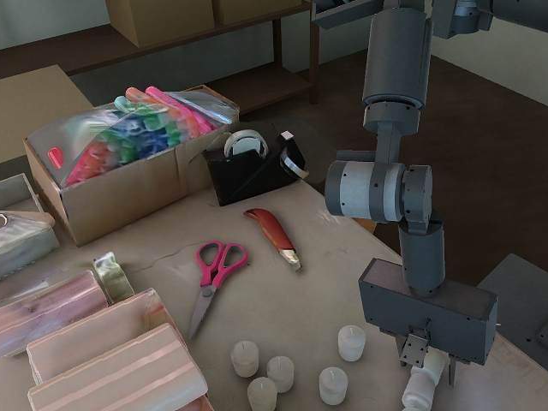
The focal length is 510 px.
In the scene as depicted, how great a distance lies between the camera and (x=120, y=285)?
817 mm

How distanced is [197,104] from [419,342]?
59.6cm

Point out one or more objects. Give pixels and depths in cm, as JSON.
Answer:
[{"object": "cardboard box", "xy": [95, 200], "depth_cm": 90.0}, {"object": "black tape dispenser", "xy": [272, 173], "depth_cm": 101.3}, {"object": "white candle", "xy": [259, 388], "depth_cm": 66.3}]

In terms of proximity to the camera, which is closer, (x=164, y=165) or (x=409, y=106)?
(x=409, y=106)

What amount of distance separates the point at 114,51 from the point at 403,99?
1.81 metres

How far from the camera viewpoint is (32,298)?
0.76m

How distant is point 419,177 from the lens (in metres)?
0.49

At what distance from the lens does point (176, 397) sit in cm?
53.6

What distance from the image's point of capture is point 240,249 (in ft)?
2.96

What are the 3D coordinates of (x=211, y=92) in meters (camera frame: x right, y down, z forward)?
(-0.135, -0.244, 1.108)

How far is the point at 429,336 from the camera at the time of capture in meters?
0.61

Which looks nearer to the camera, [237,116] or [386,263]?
[386,263]

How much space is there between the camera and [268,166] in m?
1.00

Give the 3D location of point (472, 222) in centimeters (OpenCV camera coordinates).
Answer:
(79.5, 6.7, 202.2)

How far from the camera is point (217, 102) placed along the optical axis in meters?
1.00

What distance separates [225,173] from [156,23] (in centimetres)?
134.2

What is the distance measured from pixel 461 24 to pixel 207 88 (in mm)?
538

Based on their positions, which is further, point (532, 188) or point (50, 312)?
point (532, 188)
